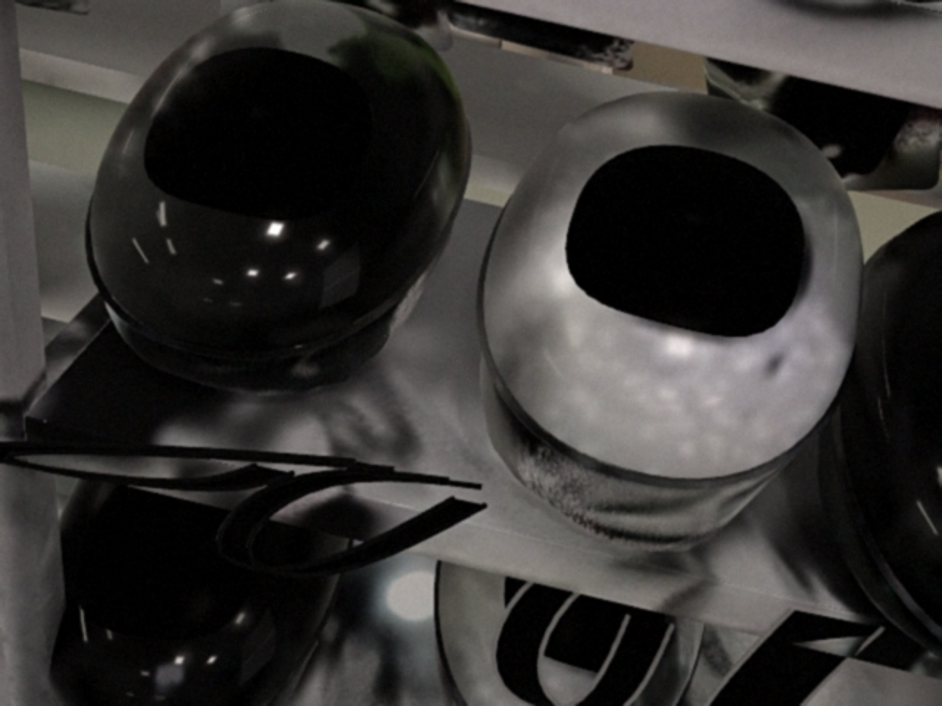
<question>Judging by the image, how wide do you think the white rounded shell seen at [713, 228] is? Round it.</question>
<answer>0.30 m</answer>
